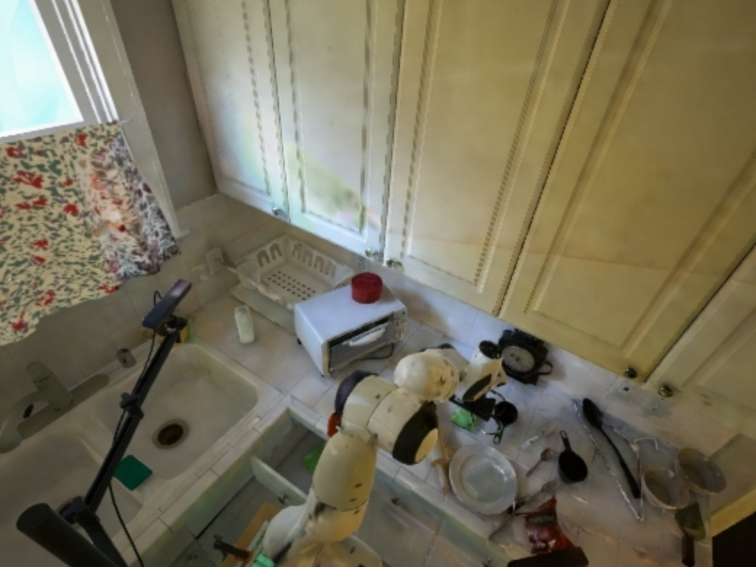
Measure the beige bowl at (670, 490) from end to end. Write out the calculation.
True span ≈ 13.4 cm
Edge pixels: (665, 467), (665, 508)
Span in the image = 508 - 467 = 41 px
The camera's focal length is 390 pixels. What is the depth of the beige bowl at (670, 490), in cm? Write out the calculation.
Depth = focal length · true span / span in the image = 390 · 13.4 / 41 = 127.5 cm
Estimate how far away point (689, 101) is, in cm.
63.7
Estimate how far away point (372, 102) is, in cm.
93.6
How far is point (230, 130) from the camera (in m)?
1.239
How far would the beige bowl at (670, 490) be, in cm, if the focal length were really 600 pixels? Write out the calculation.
Depth = focal length · true span / span in the image = 600 · 13.4 / 41 = 196.1 cm
